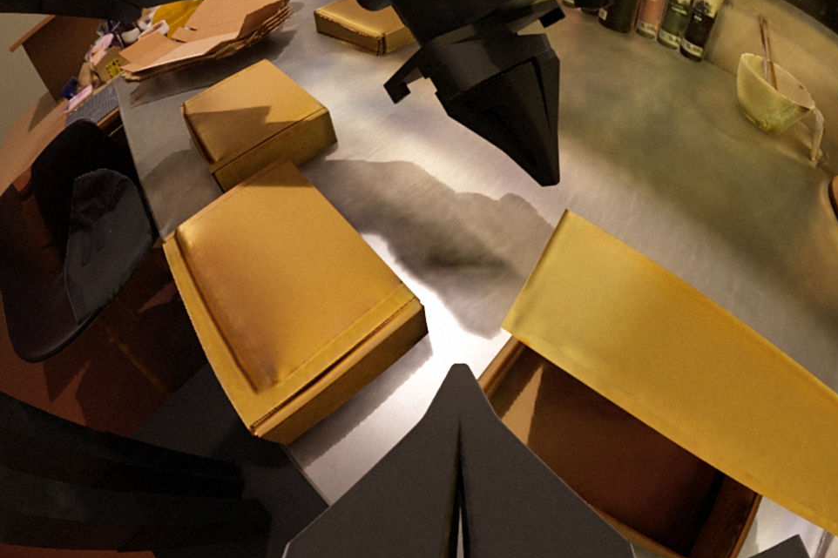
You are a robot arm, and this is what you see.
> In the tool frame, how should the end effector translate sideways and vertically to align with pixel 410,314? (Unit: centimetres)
2.7 centimetres to the left; 4.3 centimetres down
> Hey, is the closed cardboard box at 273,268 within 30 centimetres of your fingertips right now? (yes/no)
yes
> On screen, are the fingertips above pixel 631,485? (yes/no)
yes
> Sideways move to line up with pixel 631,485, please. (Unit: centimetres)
10.8 centimetres to the right
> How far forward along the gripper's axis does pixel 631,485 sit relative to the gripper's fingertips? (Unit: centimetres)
2.6 centimetres
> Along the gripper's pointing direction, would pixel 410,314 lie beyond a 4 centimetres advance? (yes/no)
yes
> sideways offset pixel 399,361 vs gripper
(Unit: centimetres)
3.7 centimetres to the left
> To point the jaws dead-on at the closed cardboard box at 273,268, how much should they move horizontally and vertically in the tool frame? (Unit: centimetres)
11.9 centimetres to the left; 2.7 centimetres down
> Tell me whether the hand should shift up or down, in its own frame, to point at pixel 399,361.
down
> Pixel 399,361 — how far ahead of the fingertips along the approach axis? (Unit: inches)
4.1 inches
